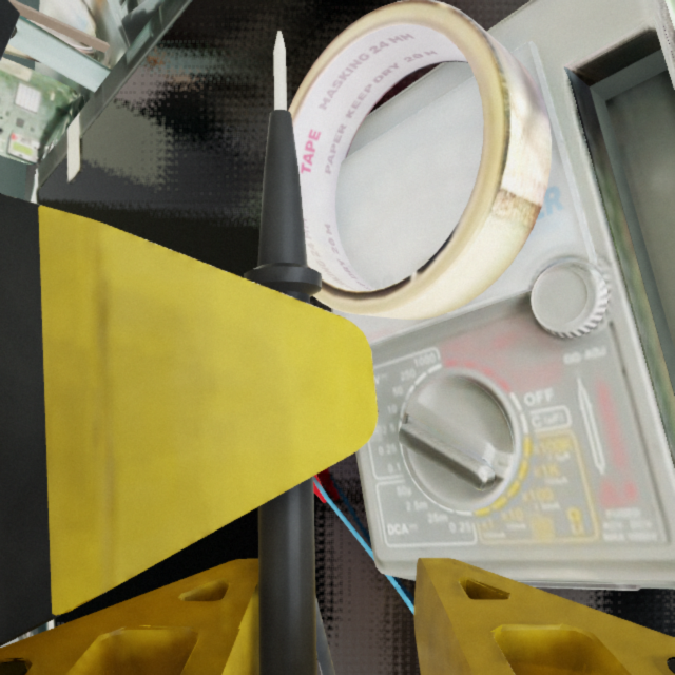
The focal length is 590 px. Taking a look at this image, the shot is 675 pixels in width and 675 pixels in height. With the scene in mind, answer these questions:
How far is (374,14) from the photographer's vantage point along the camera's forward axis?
0.567ft

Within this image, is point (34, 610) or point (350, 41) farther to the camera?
point (350, 41)

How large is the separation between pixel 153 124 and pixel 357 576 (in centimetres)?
31.5

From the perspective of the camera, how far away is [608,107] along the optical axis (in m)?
0.18

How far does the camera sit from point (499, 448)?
0.550ft

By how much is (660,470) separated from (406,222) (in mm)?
103

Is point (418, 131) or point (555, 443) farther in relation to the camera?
point (418, 131)

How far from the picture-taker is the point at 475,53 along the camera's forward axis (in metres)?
0.15

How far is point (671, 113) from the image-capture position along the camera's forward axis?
0.549 ft

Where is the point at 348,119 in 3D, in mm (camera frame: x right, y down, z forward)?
(4, -77, 208)

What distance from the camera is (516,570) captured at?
0.17 m

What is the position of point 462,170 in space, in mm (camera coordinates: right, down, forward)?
(38, -51, 179)

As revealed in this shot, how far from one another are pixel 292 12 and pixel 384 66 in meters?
0.13

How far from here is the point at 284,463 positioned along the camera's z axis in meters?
0.06

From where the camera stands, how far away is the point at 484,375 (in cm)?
17.4

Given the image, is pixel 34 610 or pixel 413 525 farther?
pixel 413 525

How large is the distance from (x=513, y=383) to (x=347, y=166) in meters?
0.10
